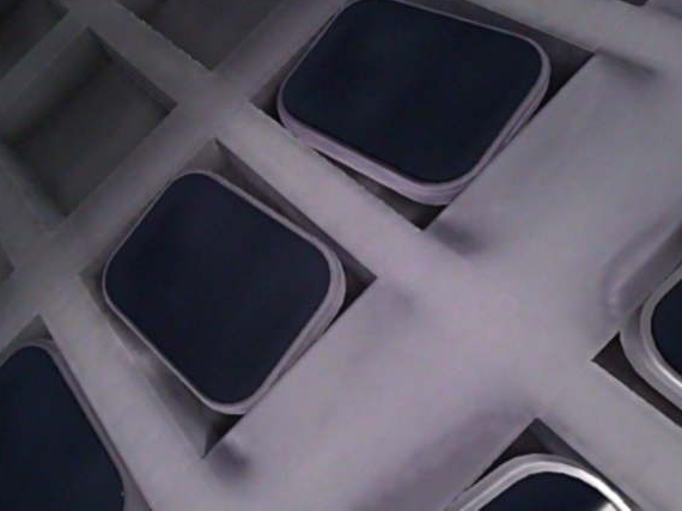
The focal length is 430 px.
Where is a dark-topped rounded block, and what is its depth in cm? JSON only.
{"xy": [462, 105], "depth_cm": 8.0}
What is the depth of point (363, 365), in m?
0.071
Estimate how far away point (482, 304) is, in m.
0.068
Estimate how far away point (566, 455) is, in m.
0.063
